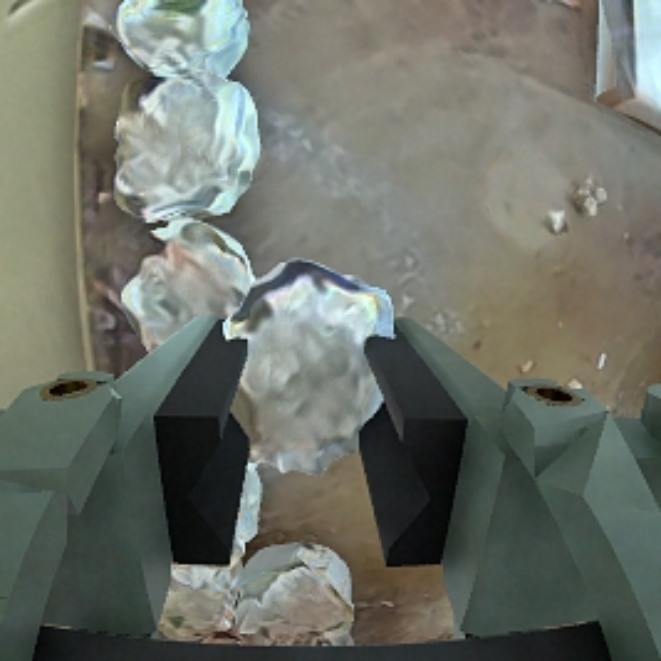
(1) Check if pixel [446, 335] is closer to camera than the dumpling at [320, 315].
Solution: No
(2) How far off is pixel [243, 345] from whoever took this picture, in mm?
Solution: Close to 81 mm.
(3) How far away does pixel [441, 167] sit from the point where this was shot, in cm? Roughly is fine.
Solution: 14 cm or so.
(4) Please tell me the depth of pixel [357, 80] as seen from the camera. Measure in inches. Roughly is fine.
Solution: Somewhere near 5 in.
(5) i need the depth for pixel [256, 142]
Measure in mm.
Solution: It's about 123 mm away.
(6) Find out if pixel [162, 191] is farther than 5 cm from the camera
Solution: Yes
